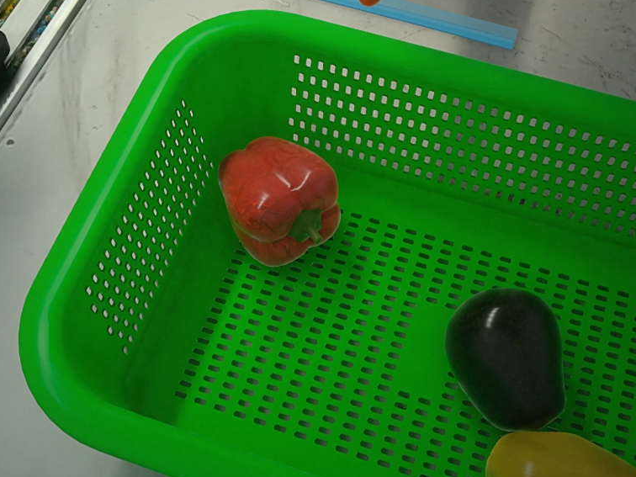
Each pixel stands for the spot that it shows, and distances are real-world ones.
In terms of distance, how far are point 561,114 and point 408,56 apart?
0.283 feet

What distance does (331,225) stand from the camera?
505 millimetres

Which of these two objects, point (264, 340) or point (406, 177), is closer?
point (264, 340)

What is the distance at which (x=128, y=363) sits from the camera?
478 mm

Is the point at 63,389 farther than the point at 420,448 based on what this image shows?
No

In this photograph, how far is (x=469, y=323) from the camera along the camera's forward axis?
454 mm

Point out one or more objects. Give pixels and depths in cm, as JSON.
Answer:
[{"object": "dark avocado", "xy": [521, 328], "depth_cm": 44.5}, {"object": "green plastic basket", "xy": [108, 397], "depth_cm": 43.5}, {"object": "red bell pepper", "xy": [280, 204], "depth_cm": 47.5}]

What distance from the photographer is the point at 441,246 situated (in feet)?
1.75

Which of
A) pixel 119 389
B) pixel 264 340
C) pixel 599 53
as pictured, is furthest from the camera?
pixel 599 53

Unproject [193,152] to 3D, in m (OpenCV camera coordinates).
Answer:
(-0.071, -0.049, 0.505)

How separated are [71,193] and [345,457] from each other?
0.24 m

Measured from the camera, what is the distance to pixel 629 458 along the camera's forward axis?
1.552 feet

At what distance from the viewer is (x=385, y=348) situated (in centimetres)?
49.9

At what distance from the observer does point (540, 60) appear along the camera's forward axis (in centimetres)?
61.3

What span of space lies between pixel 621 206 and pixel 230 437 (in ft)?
0.83

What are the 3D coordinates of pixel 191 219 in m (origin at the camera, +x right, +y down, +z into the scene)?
(-0.075, -0.011, 0.520)

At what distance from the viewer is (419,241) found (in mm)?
534

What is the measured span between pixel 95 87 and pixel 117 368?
216 mm
